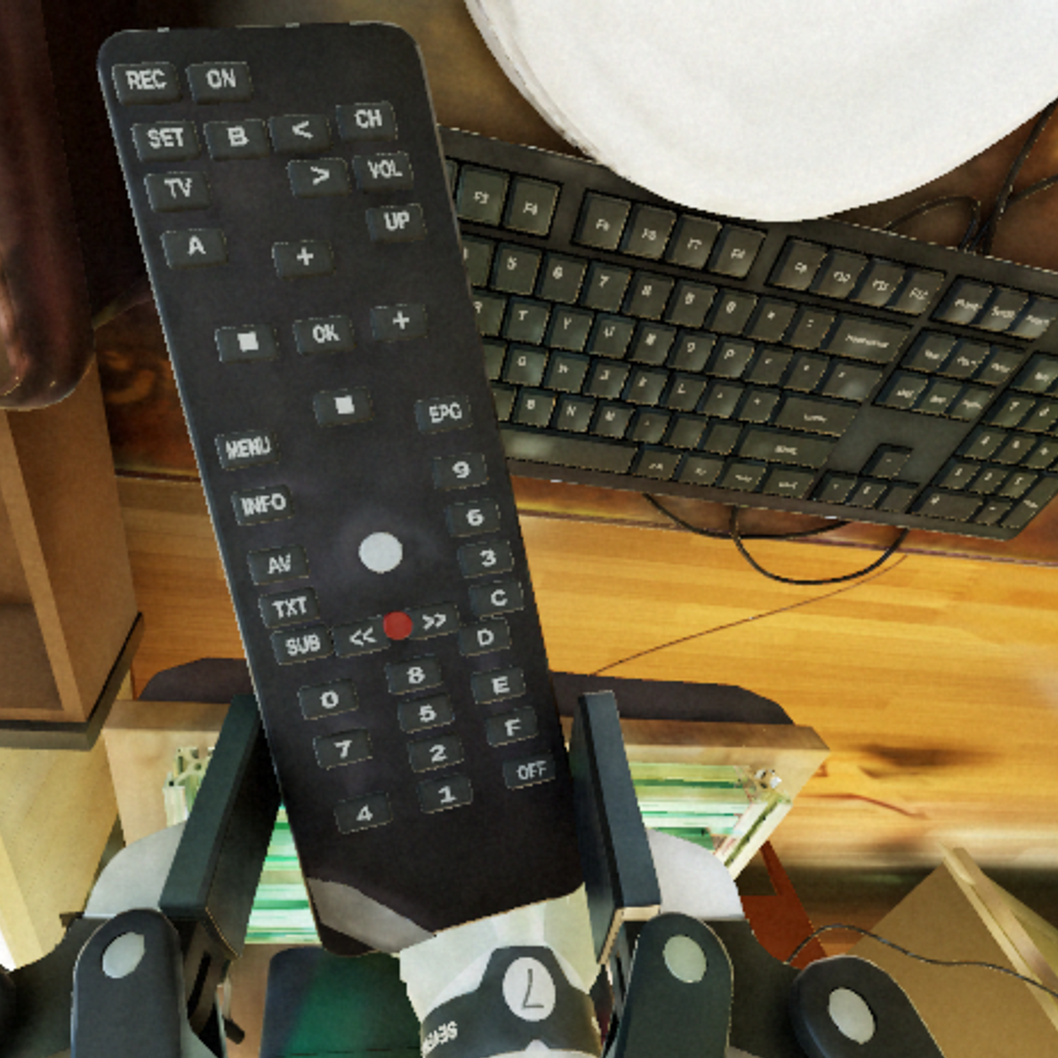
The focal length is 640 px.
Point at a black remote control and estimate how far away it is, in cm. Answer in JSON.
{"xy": [302, 227], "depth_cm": 10.6}
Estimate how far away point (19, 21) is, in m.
0.135
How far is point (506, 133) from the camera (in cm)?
25.0
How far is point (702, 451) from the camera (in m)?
0.321
